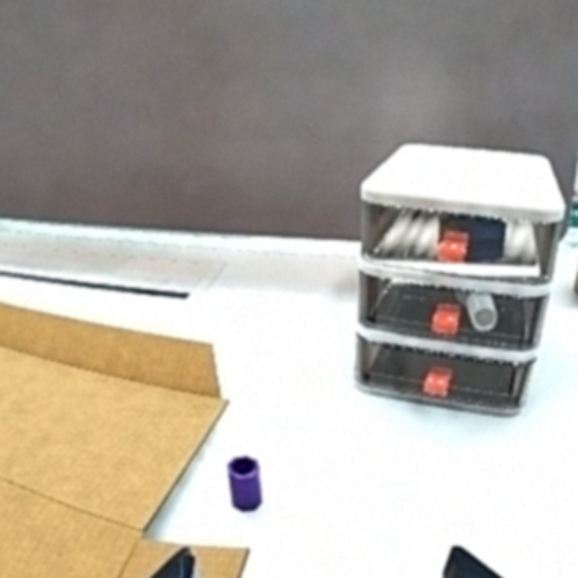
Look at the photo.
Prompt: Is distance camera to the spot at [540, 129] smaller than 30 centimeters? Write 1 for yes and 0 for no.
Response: 0

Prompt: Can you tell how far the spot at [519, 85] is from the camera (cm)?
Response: about 50.9 centimeters

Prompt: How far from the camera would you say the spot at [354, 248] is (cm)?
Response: about 65.5 centimeters

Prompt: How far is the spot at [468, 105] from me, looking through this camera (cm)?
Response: about 52.9 centimeters

